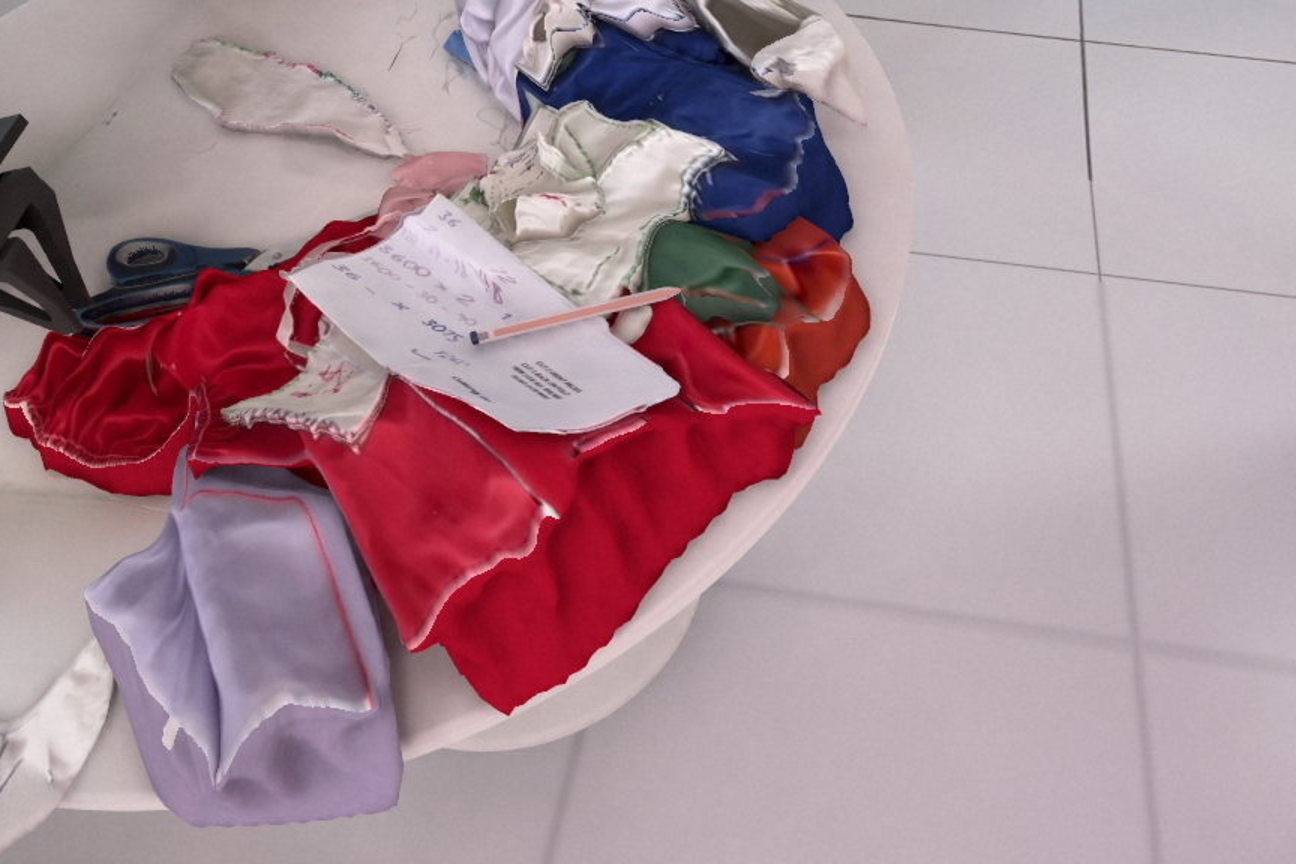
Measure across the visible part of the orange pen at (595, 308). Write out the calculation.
Physical size: about 12.3 cm
Edge pixels: (471, 339), (682, 288)
Size in the image = sqrt((682 - 471)^2 + (339 - 288)^2) = 217 px
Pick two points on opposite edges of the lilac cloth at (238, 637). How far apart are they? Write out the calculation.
Physical size: about 13.0 cm
Edge pixels: (109, 666), (377, 607)
Size in the image = sqrt((377 - 109)^2 + (666 - 607)^2) = 274 px
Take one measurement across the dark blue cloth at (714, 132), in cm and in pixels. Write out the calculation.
Physical size: about 23.3 cm
Edge pixels: (574, 45), (853, 218)
Size in the image = sqrt((853 - 574)^2 + (218 - 45)^2) = 328 px
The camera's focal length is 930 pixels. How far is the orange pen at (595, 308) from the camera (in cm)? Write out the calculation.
Distance from the camera = focal length * physical size / size in the image = 930 * 12.3 / 217 = 52.7 cm
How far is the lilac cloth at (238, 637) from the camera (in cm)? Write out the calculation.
Distance from the camera = focal length * physical size / size in the image = 930 * 13.0 / 274 = 44.1 cm
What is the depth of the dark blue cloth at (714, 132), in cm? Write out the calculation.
Distance from the camera = focal length * physical size / size in the image = 930 * 23.3 / 328 = 66.1 cm
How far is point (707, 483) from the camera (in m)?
0.52
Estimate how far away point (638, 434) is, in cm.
46.9
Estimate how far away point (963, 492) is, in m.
1.30
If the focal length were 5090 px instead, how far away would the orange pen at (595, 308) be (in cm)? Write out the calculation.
Distance from the camera = focal length * physical size / size in the image = 5090 * 12.3 / 217 = 288.5 cm
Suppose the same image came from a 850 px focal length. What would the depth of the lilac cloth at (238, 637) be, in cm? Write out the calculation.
Distance from the camera = focal length * physical size / size in the image = 850 * 13.0 / 274 = 40.3 cm
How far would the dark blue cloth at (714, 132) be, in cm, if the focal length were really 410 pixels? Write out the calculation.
Distance from the camera = focal length * physical size / size in the image = 410 * 23.3 / 328 = 29.1 cm
